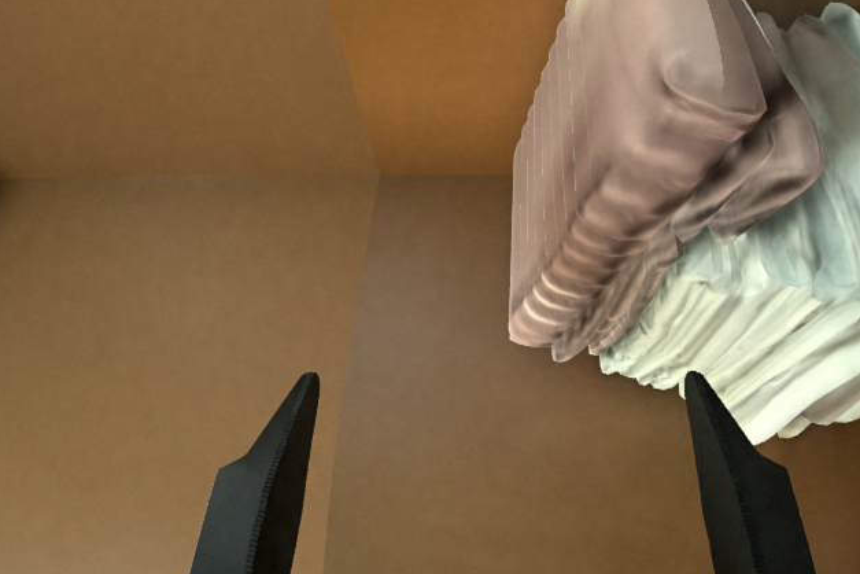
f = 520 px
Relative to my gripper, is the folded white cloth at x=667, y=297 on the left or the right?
right
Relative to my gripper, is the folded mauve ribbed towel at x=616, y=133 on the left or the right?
right
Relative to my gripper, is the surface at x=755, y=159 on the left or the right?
right
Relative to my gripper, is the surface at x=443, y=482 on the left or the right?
left
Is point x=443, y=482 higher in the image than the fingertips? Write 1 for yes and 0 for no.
0
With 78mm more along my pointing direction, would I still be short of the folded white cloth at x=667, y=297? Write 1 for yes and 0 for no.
1
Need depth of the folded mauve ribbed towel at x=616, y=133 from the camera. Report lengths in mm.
roughly 259mm
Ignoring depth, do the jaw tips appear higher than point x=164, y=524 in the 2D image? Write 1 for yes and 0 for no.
1
